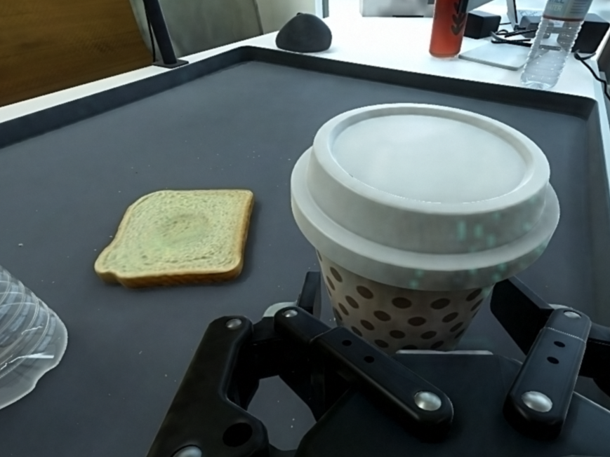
**How much does the black computer mouse measure along its longest side? A rough figure will do.**
approximately 5 inches

**Of the two, the black computer mouse and the water bottle at (560, 11), which is closest to the camera?**
the water bottle

